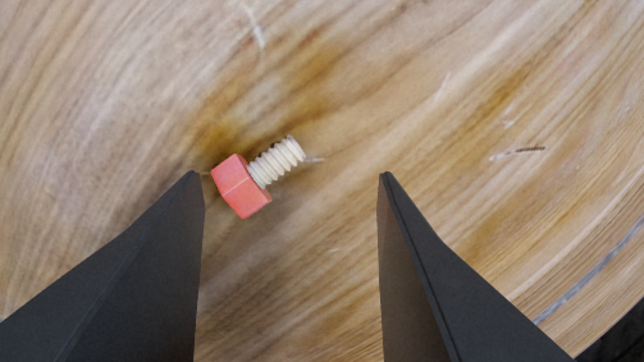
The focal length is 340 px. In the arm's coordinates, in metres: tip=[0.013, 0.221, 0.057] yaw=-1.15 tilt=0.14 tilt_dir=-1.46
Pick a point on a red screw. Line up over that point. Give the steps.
Red screw: at (251, 193)
Where the gripper would land: (282, 117)
Error right in the image: about -0.013 m
Error up in the image: about -0.019 m
Image right, in the arm's axes = (cos(yaw), sin(yaw)) = (cos(-1.15), sin(-1.15)) = (0.408, -0.913)
Image up, in the arm's axes = (-sin(yaw), cos(yaw)) = (0.913, 0.408)
Move = error right * image right + error up * image up = -0.013 * (0.408, -0.913) + (-0.019) * (0.913, 0.408) = (-0.023, 0.004) m
New position = tip + move = (0.013, 0.221) + (-0.023, 0.004) = (-0.010, 0.225) m
Length of the move = sqrt((-0.023)^2 + 0.004^2) = 0.023 m
Lined up before the move (within 0.02 m)? 0.023 >= 0.02, so no
